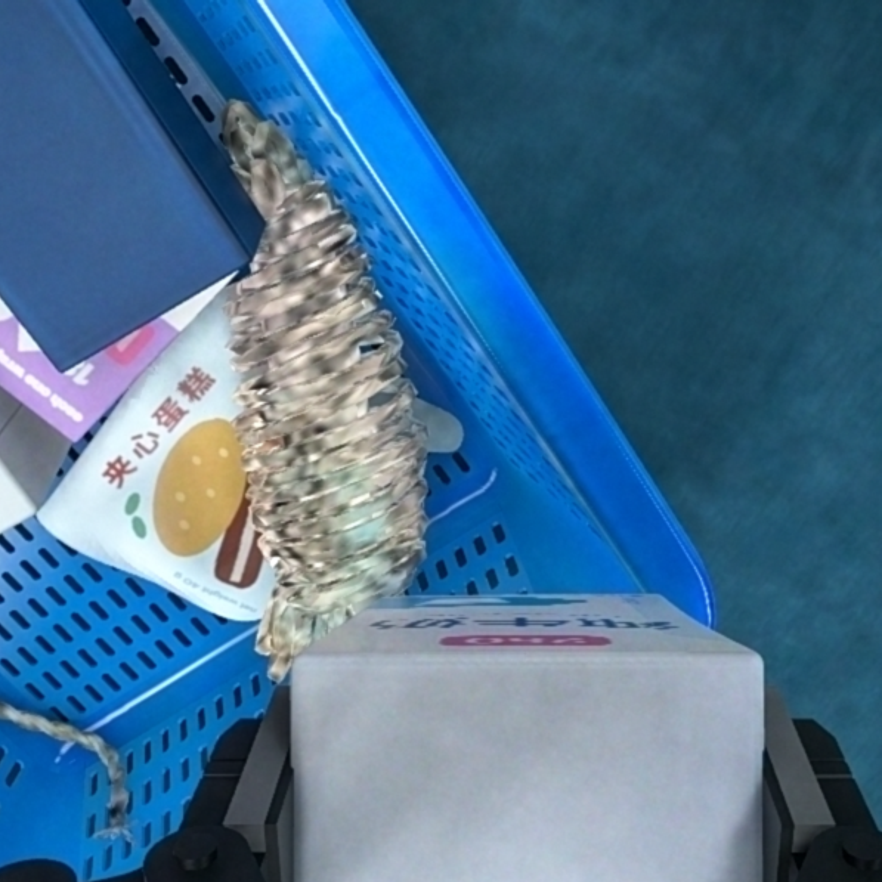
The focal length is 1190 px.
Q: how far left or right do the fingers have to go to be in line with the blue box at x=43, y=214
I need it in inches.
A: left by 4.1 in
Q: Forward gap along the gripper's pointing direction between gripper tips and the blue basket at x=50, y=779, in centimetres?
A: 18.9 cm
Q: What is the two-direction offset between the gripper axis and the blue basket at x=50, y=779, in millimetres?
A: left by 160 mm, then down by 134 mm
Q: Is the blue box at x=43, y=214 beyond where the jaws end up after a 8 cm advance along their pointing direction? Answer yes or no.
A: yes
